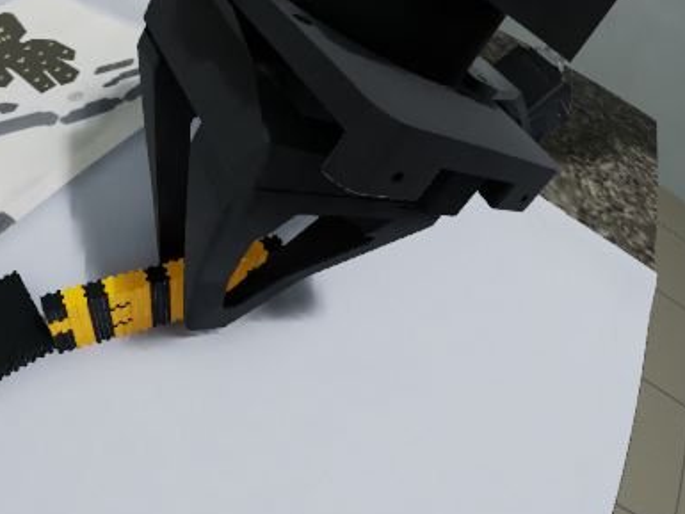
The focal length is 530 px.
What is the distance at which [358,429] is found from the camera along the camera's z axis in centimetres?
15.9

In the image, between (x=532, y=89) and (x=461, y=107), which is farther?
(x=532, y=89)

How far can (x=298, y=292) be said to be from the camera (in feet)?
0.613

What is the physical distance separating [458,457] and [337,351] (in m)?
0.053

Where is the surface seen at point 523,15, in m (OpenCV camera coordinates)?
(0.033, -0.043, 0.085)

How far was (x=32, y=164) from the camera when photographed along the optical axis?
191 millimetres

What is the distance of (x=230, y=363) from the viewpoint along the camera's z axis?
16.2cm

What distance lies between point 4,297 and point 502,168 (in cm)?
15.1

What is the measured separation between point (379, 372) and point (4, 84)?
22.4 centimetres

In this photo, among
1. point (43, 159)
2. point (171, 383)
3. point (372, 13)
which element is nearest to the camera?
point (372, 13)

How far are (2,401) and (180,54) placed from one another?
112mm

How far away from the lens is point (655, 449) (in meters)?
1.156

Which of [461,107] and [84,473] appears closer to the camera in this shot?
[461,107]

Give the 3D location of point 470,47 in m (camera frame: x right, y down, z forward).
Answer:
(0.026, -0.042, 0.101)

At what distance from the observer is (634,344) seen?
8.25 inches

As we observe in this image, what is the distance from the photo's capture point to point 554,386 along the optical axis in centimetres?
18.7

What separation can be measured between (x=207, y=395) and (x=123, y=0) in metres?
0.269

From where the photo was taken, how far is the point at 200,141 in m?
0.098

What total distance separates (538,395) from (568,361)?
24 millimetres

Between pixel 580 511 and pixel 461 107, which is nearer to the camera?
pixel 461 107

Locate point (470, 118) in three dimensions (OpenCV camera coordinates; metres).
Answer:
(0.024, -0.026, 0.097)

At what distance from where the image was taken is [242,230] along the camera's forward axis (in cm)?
10.3

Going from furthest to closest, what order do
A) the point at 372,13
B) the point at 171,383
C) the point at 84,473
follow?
1. the point at 171,383
2. the point at 84,473
3. the point at 372,13
